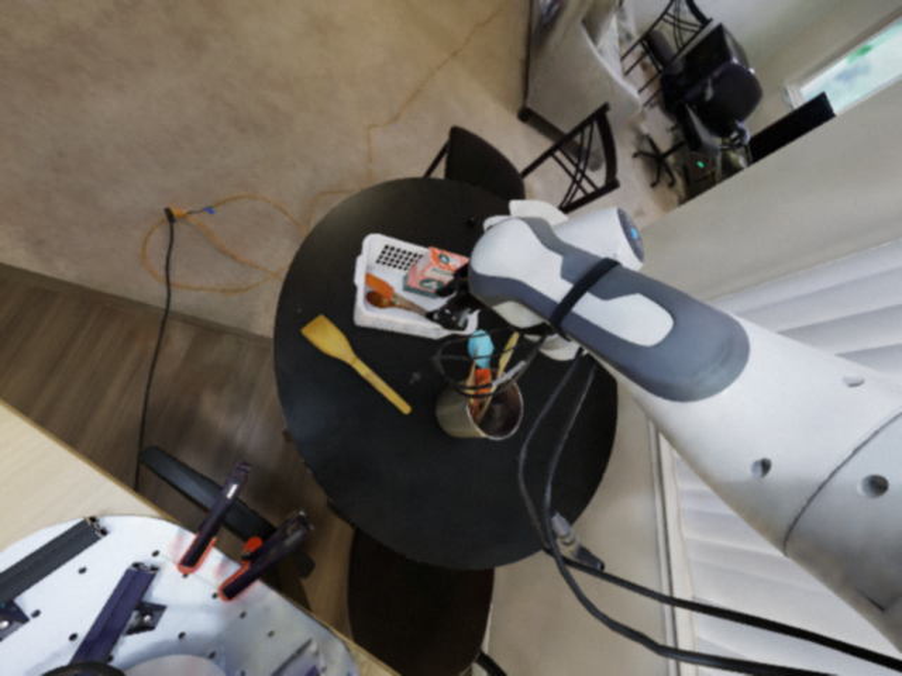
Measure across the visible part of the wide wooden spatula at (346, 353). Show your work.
True size ≈ 29.4 cm
Endpoints: (310, 322), (411, 409)
Size in pixels = sqrt((411 - 310)^2 + (409 - 322)^2) = 133 px
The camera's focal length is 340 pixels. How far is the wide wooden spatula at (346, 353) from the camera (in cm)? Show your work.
Distance from the camera = focal length * true size / size in pixels = 340 * 29.4 / 133 = 75.2 cm
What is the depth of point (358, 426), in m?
0.72
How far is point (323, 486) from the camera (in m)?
0.66
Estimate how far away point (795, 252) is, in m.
0.87
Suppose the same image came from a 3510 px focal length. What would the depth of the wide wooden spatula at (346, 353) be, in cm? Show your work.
Distance from the camera = focal length * true size / size in pixels = 3510 * 29.4 / 133 = 775.9 cm
